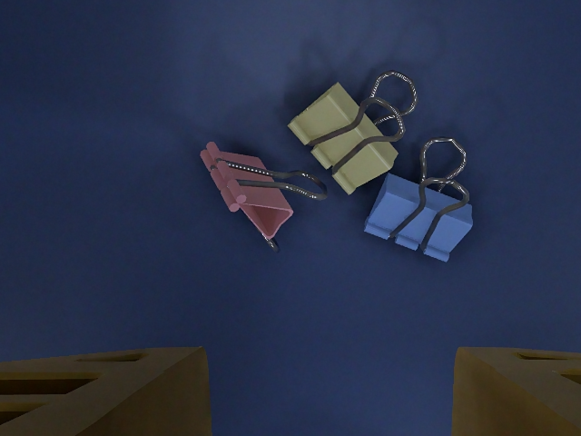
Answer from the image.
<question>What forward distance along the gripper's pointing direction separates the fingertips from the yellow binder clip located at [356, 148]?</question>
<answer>43 mm</answer>
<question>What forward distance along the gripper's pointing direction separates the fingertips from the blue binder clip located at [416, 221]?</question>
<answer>45 mm</answer>
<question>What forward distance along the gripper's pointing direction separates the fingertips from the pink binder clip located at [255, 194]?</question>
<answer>37 mm</answer>
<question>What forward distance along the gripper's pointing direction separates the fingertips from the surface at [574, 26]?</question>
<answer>51 mm</answer>
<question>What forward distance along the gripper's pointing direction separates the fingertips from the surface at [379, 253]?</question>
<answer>51 mm</answer>
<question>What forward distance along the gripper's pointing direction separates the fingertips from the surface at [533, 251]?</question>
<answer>51 mm</answer>
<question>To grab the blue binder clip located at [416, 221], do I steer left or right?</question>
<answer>Right</answer>
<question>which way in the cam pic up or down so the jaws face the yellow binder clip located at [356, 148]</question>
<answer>Up</answer>
